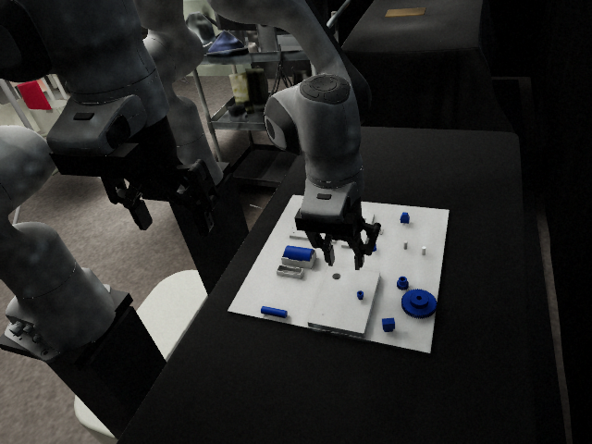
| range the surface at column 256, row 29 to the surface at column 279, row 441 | 1705 mm. |
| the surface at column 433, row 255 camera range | 871 mm. |
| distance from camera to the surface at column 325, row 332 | 770 mm. |
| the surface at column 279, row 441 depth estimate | 637 mm. |
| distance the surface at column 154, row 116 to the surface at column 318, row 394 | 494 mm. |
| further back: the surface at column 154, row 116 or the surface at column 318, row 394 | The surface at column 318, row 394. |
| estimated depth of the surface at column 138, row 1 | 831 mm. |
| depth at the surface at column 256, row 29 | 1864 mm. |
